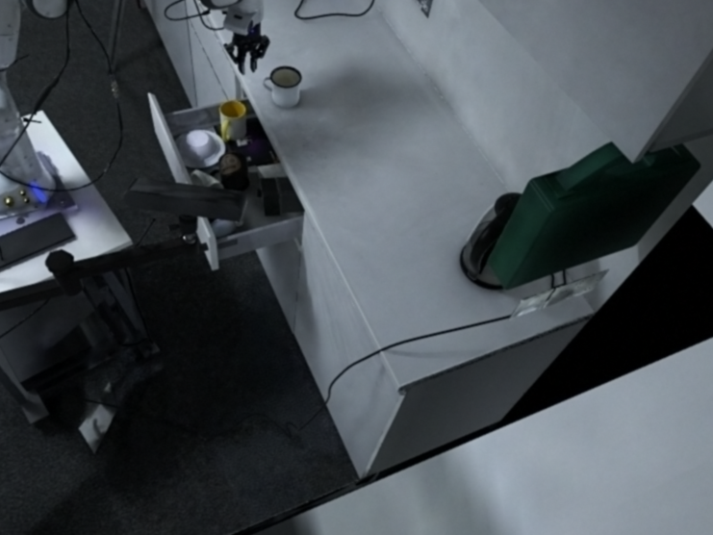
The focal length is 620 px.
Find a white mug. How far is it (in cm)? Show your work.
Location: (286, 89)
Endpoints: (271, 71), (299, 99)
Size in the image = sqrt((299 - 271)**2 + (99 - 71)**2) = 40 px
Actual size ~ 11.2 cm
Depth = focal length * actual size / size in the image = 620 * 11.2 / 40 = 173.6 cm
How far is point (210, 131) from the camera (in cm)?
206.6
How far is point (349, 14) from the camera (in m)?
2.133
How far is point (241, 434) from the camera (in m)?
2.263
